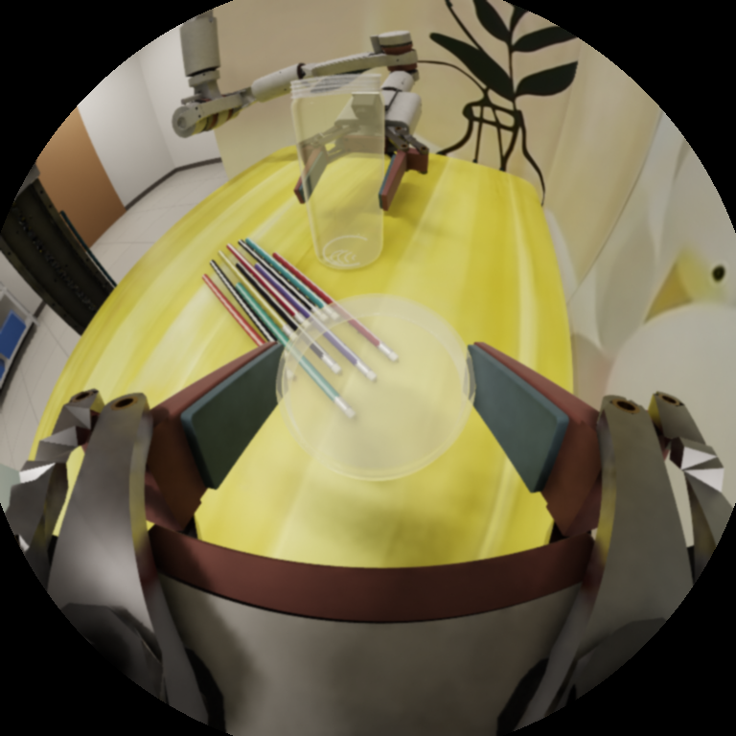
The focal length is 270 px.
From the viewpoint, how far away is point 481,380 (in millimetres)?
83

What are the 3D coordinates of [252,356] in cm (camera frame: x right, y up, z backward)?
(-3.7, 0.4, -8.0)

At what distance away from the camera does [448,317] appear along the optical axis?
0.225 m

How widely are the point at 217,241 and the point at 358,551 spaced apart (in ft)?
1.242

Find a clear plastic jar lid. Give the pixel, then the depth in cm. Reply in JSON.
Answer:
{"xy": [346, 437], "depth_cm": 8.2}

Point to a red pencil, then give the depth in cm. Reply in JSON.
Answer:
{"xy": [248, 330], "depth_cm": 21.4}

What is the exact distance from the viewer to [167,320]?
235 mm

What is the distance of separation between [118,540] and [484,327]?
0.247 metres

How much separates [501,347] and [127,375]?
36.7 cm

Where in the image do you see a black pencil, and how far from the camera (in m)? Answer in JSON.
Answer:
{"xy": [269, 298], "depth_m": 0.230}

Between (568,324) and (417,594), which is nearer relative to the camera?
(417,594)

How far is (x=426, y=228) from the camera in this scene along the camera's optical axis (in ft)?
0.952

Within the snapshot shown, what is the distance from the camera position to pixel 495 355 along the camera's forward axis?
0.261 ft

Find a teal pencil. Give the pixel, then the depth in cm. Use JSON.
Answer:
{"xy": [272, 261], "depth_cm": 25.6}

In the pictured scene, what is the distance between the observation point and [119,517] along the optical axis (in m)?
0.014

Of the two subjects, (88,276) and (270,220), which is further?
(88,276)

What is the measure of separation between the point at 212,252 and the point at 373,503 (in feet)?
1.102

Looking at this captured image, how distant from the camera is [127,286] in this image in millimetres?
274

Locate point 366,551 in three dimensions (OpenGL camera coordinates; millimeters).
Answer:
(-1, -116, -143)

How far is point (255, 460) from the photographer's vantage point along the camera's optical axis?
0.171 meters
